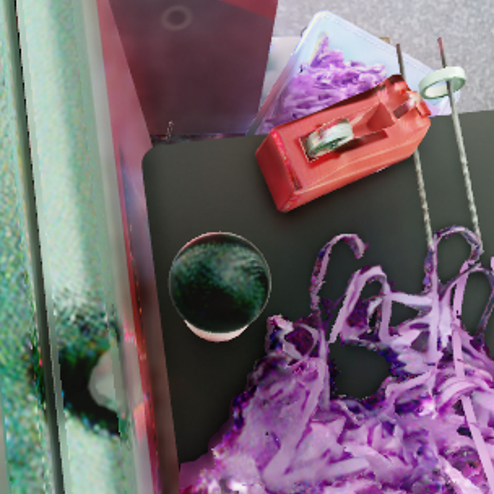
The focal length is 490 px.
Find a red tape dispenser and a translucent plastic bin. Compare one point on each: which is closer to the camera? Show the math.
Red tape dispenser: pixel (385, 145), depth: about 43.6 cm
Translucent plastic bin: pixel (379, 52), depth: about 88.8 cm
Depths: 43.6 < 88.8
Closer: red tape dispenser
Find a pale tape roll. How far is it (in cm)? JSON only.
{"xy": [437, 75], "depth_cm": 49.5}
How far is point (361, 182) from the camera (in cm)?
48.8
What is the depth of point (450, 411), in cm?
44.0
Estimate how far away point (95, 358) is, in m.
0.290
